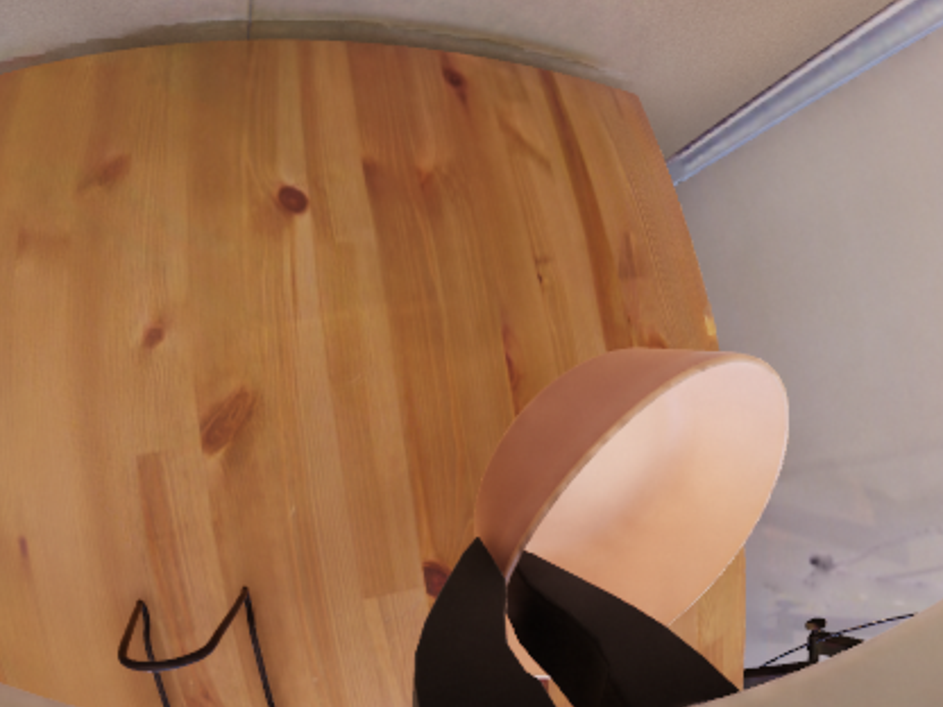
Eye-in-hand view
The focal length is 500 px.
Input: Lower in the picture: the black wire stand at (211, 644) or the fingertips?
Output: the black wire stand at (211, 644)
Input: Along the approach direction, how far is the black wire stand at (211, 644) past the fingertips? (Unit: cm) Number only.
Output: 5.5
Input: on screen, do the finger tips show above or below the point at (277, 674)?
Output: above
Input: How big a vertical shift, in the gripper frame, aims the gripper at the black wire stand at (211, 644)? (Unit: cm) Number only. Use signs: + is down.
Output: 6.7
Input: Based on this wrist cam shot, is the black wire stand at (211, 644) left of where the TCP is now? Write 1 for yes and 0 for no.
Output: 1
